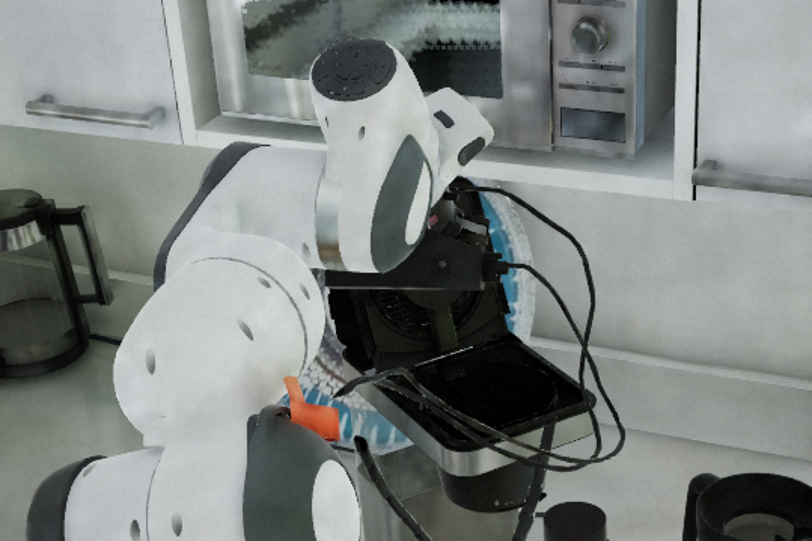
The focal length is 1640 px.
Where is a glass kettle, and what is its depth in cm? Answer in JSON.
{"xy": [58, 362], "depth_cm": 247.1}
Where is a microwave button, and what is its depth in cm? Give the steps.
Location: (610, 122)
Opposite edges: (562, 121), (625, 127)
Apparent span = sqrt((625 - 562)^2 + (127 - 121)^2) = 63 px
True span ≈ 6.4 cm
Depth = focal length * true span / apparent span = 1640 * 6.4 / 63 = 166.6 cm
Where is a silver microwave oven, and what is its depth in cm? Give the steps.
Location: (600, 89)
Opposite edges: (552, 67), (644, 67)
Apparent span = 644 - 552 = 92 px
True span ≈ 8.8 cm
Depth = focal length * true span / apparent span = 1640 * 8.8 / 92 = 156.9 cm
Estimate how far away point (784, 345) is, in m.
2.039
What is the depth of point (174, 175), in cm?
236.9
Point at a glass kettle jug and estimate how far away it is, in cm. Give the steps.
Location: (45, 299)
Opposite edges: (4, 190), (46, 358)
Apparent span = sqrt((46 - 4)^2 + (358 - 190)^2) = 173 px
True span ≈ 25.7 cm
Depth = focal length * true span / apparent span = 1640 * 25.7 / 173 = 243.6 cm
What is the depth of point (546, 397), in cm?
166.5
